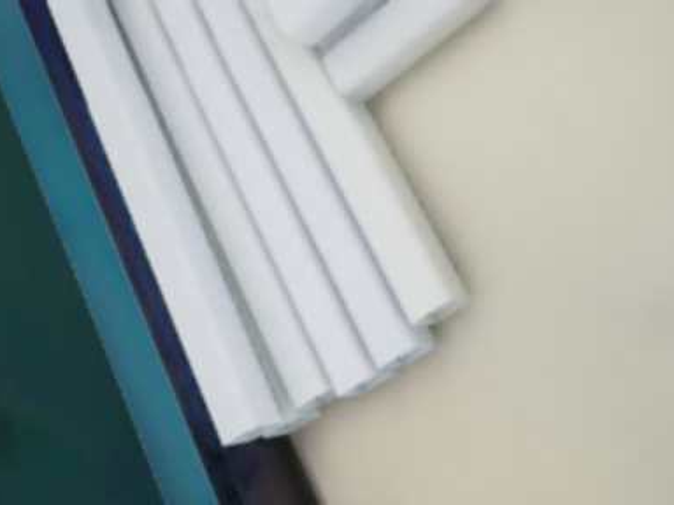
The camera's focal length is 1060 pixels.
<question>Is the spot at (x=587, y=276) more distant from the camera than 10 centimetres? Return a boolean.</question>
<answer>True</answer>
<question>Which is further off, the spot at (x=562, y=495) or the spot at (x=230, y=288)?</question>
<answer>The spot at (x=230, y=288).</answer>
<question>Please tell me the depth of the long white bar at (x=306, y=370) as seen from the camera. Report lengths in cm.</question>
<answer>Around 37.1 centimetres.</answer>
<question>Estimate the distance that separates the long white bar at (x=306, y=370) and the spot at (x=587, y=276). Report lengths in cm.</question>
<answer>Around 10.2 centimetres.</answer>
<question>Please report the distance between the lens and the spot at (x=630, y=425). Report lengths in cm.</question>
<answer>Around 32.7 centimetres.</answer>
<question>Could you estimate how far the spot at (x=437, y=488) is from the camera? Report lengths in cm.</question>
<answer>Around 36.3 centimetres.</answer>
